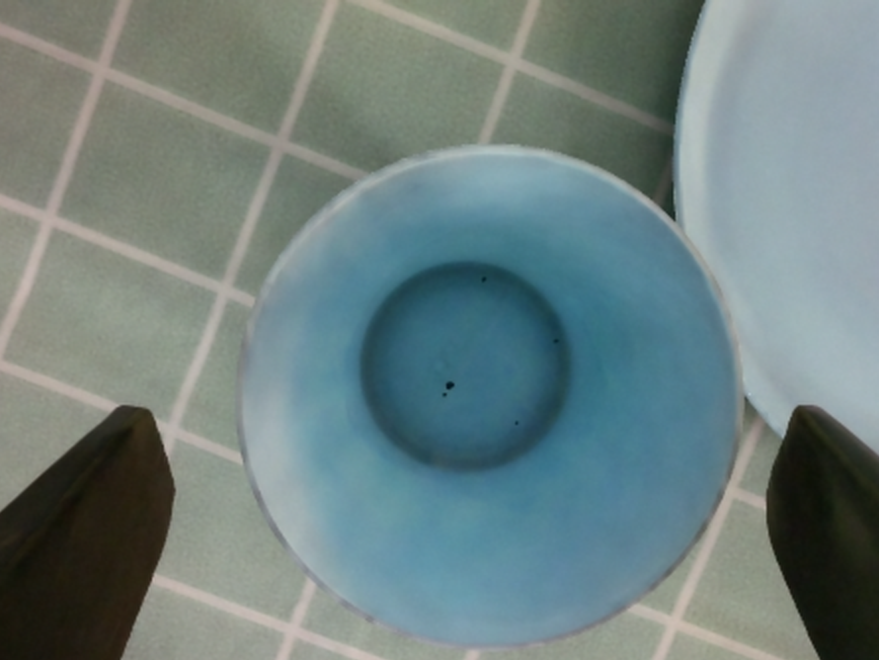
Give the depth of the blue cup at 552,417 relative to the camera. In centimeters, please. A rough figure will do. Looks like 19 centimeters.
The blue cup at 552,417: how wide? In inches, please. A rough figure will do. Close to 3 inches.
